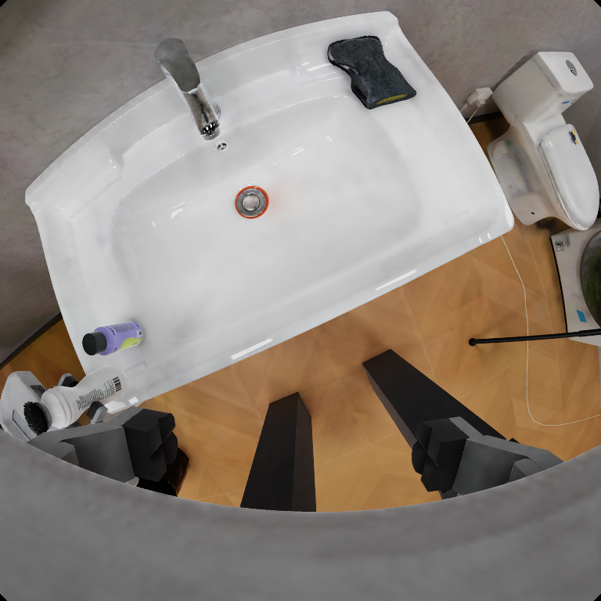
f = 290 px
Which lies at a shorter distance from the camera: the purple bottle located at (118, 336) or the tap located at (169, 55)? Reply in plain English. -> Measured from the camera, the closer of the purple bottle located at (118, 336) and the tap located at (169, 55) is the tap.
So how far away from us is the white bottle located at (106, 391) in this picture? Reply in plain English. -> The distance from the camera to the white bottle located at (106, 391) comes out to 26.1cm.
How far does the camera sit from pixel (374, 321)? Reply in plain English. -> The distance from the camera to pixel (374, 321) comes out to 119.5cm.
Which of pixel (172, 293) and pixel (563, 122) is at the front, depth-wise? Reply in plain English. -> Comparing how far pixel (172, 293) and pixel (563, 122) are from the camera, the nearer is pixel (172, 293).
I want the one farther from the camera, pixel (207, 394) or pixel (363, 230). Reply in plain English. -> Ranking pixel (207, 394) and pixel (363, 230) by depth, the farther comes out as pixel (207, 394).
